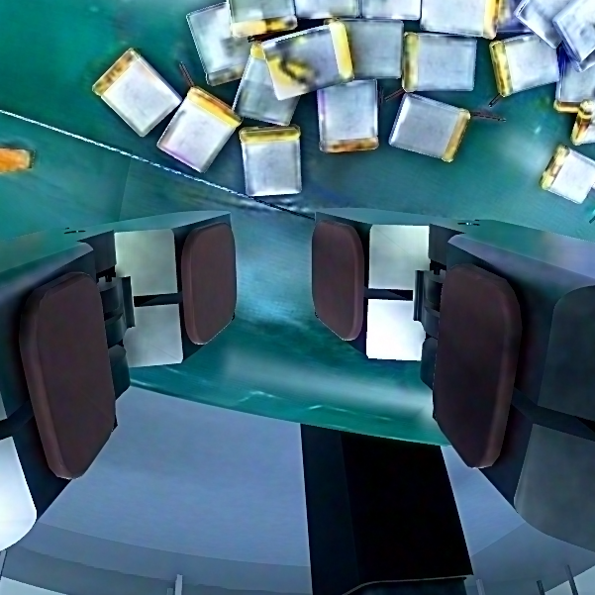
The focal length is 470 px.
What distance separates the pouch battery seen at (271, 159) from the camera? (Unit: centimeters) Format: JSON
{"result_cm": 15.3}
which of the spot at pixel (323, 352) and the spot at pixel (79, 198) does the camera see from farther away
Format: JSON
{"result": "spot at pixel (323, 352)"}
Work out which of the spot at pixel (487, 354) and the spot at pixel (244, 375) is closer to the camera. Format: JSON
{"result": "spot at pixel (487, 354)"}
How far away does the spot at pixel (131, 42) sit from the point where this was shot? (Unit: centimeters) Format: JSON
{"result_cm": 12.6}
